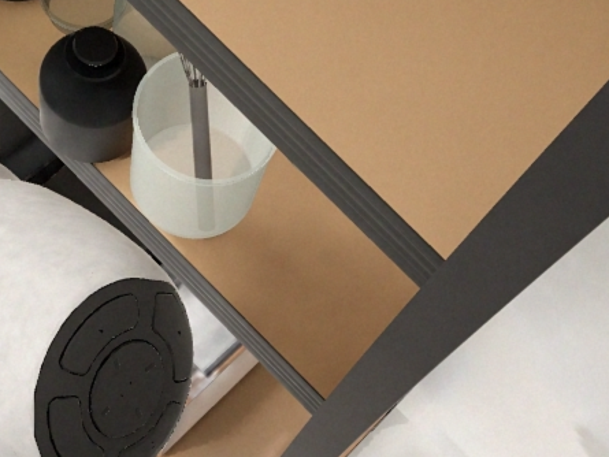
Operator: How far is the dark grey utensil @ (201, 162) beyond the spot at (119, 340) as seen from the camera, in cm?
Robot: The dark grey utensil @ (201, 162) is 58.1 centimetres farther back.
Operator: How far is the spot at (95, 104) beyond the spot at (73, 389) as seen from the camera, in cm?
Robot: The spot at (95, 104) is 57.4 centimetres farther back.
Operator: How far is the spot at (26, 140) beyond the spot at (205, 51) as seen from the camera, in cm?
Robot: The spot at (26, 140) is 121.4 centimetres farther back.
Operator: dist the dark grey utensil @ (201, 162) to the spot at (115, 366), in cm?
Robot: approx 58.8 centimetres
